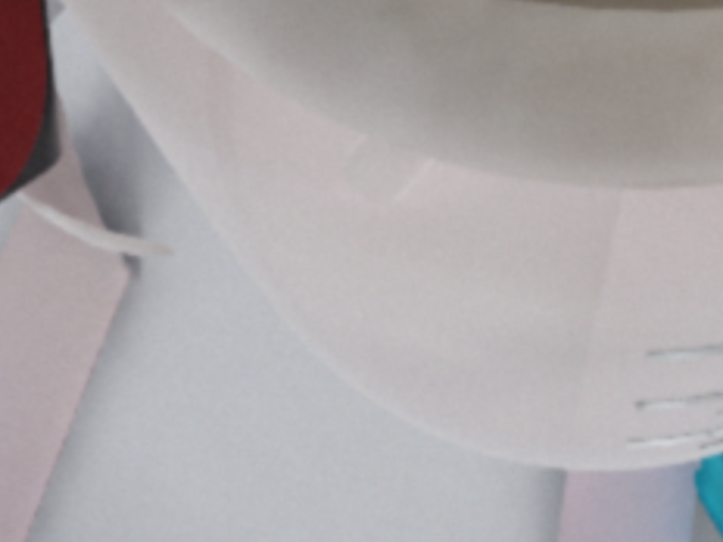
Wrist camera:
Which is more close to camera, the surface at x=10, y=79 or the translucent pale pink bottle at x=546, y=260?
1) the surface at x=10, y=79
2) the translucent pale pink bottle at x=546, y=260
2
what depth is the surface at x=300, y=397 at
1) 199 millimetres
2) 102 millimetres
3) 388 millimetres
3
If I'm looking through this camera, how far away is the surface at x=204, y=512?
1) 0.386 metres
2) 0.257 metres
1
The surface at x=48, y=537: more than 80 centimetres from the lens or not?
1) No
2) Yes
1
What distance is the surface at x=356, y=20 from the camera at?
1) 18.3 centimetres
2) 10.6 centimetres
2
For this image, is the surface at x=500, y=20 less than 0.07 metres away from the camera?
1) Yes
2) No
2
